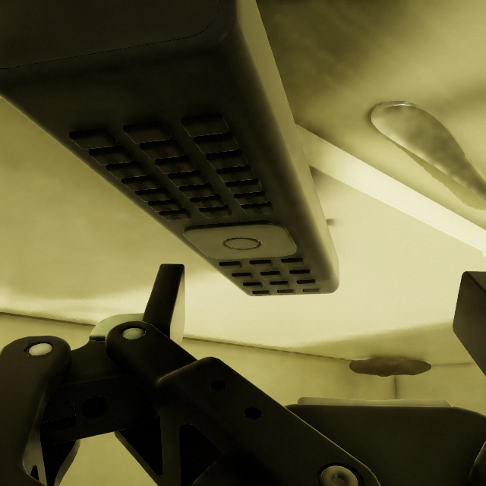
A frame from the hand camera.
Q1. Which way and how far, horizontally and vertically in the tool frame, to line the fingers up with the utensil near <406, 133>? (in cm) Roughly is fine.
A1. Go 3 centimeters to the right and 4 centimeters up.

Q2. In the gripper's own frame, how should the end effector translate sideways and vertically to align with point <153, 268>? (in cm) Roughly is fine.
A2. In gripper coordinates, pointing the fingers straight at point <153, 268> calls for a shift of 8 centimeters to the left and 5 centimeters down.

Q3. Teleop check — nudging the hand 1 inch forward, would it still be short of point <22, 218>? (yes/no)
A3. yes

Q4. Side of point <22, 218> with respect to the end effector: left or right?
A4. I'd say left.

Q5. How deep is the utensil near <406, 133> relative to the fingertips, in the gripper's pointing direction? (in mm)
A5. I'd say 18 millimeters.

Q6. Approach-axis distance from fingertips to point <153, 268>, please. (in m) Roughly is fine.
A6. About 0.12 meters, forward only.

